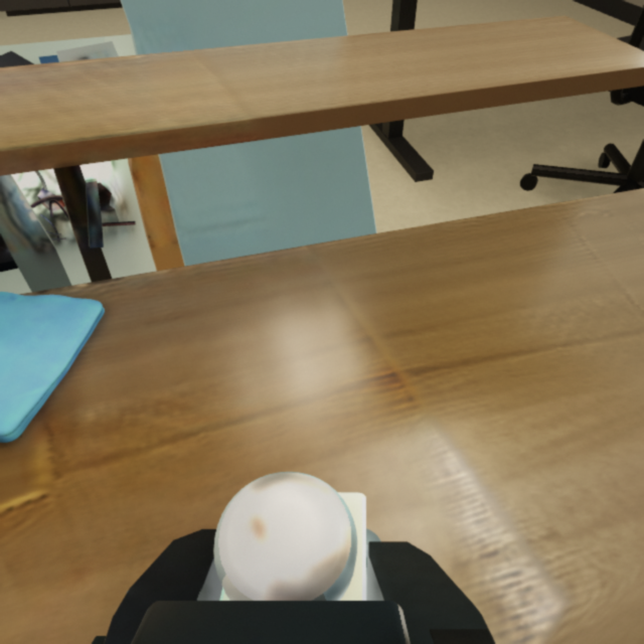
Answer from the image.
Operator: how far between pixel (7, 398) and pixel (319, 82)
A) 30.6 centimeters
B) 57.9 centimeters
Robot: A
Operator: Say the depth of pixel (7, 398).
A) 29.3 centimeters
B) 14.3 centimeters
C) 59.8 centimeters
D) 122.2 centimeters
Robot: A
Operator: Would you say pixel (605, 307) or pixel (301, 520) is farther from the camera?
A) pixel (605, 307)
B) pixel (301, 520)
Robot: A
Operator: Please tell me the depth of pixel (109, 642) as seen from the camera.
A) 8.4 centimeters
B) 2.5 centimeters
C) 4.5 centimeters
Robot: A
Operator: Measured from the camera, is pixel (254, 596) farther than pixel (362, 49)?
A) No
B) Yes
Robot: A
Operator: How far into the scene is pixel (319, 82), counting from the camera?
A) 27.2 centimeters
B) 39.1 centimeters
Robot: B
